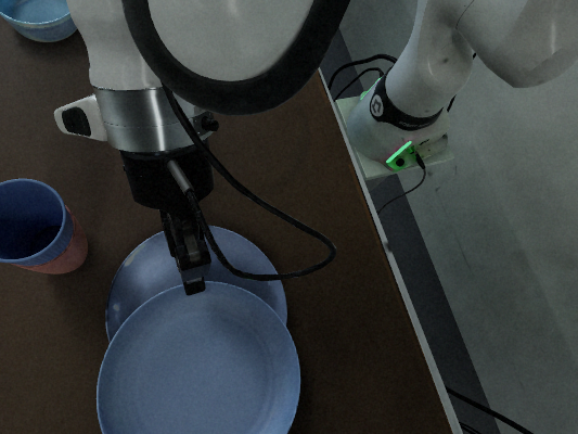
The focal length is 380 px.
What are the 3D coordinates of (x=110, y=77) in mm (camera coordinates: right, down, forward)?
(-122, -95, 255)

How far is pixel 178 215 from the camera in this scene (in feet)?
1.050

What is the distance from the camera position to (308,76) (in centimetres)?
18.2

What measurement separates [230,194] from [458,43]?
402 millimetres

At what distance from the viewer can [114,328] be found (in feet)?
1.480

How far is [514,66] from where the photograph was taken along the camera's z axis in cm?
46.3

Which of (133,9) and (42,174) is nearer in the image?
(133,9)

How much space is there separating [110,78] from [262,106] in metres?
0.132

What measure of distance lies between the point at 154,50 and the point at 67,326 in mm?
417

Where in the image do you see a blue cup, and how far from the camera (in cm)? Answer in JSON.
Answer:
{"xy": [21, 234], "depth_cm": 42.1}

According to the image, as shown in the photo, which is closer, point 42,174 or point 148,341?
point 148,341

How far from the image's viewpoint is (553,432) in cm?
111.3

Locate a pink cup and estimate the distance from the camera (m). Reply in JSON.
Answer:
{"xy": [78, 254], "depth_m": 0.432}

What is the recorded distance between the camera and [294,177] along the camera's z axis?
595mm

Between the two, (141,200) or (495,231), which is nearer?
(141,200)

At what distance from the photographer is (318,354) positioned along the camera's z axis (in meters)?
0.519

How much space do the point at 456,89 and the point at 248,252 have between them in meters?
0.402

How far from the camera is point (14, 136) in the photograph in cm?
51.5

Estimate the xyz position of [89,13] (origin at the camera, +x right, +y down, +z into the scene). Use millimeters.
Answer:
(-125, -127, 233)
